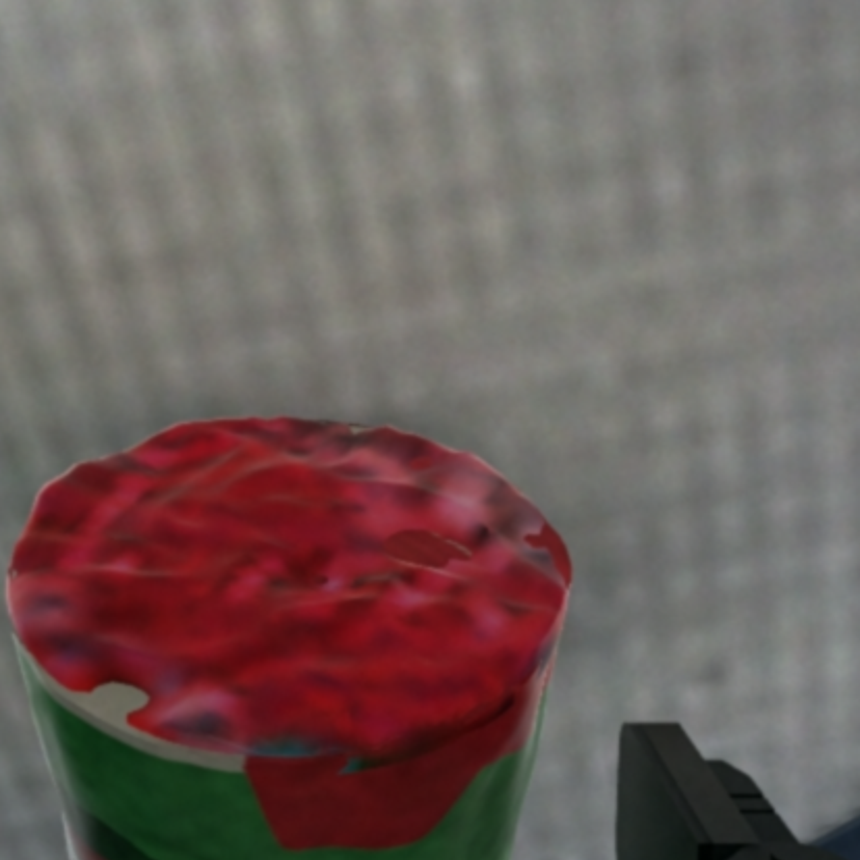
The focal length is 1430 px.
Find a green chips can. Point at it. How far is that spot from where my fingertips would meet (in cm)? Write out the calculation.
Where the fingertips would meet: at (292, 772), depth ≈ 19.3 cm
Green chips can: at (217, 798), depth ≈ 15.7 cm
Ahead = object depth - fingertip depth = 15.7 - 19.3 = -3.6 cm
Right of the fingertips ≈ -0.8 cm
Down from the fingertips ≈ -0.6 cm
Total distance = √(ahead² + right² + down²) = √((-3.6)² + (-0.8)² + (-0.6)²) = 3.7 cm
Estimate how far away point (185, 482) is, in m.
0.194
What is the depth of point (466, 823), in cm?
17.2
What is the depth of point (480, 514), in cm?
18.8
